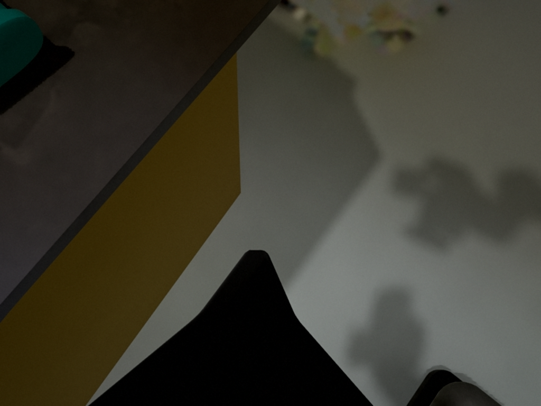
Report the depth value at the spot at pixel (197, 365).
6.7 cm
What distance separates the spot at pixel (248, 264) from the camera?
10.4 cm
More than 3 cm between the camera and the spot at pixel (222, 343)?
yep
